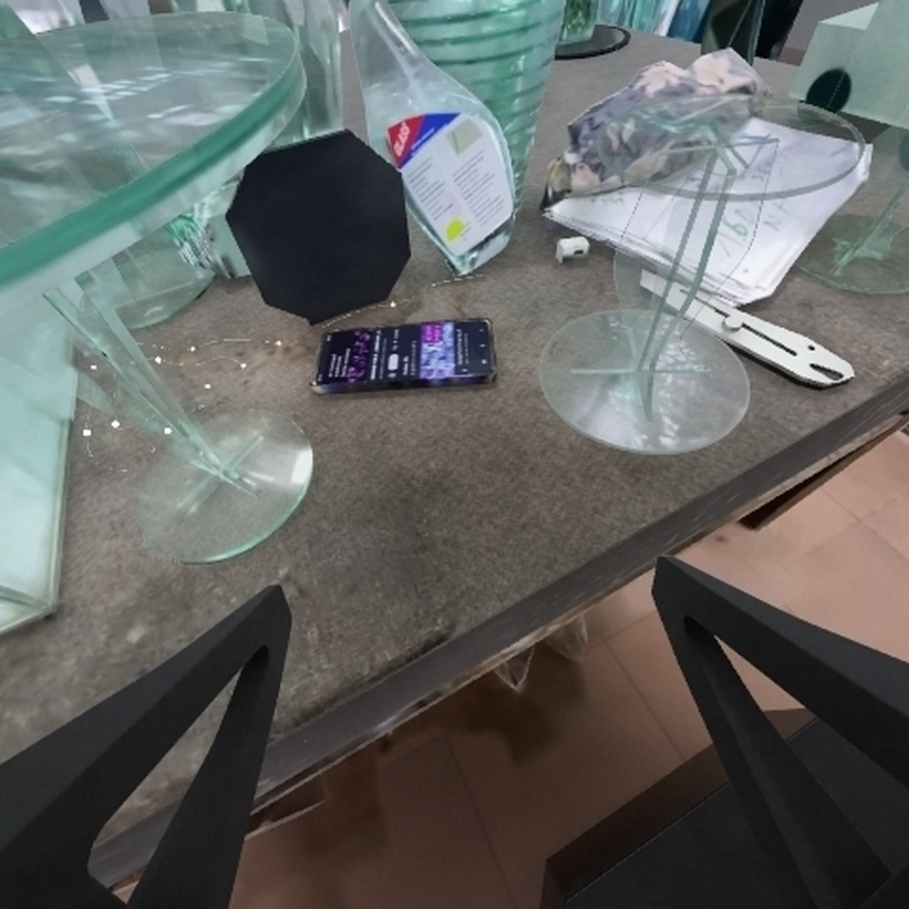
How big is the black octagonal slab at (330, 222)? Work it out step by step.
Actual size ≈ 14.2 cm
Opposite edges: (242, 253), (405, 197)
Size in pixels = √((405 - 242)² + (253 - 197)²) = 172 px
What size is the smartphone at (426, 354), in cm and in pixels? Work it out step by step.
Actual size ≈ 15.4 cm
Opposite edges: (314, 364), (495, 349)
Size in pixels = √((495 - 314)² + (364 - 349)²) = 182 px
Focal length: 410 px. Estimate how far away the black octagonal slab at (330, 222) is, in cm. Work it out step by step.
Depth = focal length × actual size / size in pixels = 410 × 14.2 / 172 = 33.8 cm
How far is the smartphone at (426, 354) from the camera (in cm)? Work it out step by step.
Depth = focal length × actual size / size in pixels = 410 × 15.4 / 182 = 34.7 cm
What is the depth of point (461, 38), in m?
0.316
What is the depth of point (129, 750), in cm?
6.0
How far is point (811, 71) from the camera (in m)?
0.485
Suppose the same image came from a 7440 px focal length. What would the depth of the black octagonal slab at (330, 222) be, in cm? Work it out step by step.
Depth = focal length × actual size / size in pixels = 7440 × 14.2 / 172 = 614.2 cm
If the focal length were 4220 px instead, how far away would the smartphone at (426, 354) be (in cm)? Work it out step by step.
Depth = focal length × actual size / size in pixels = 4220 × 15.4 / 182 = 357.1 cm
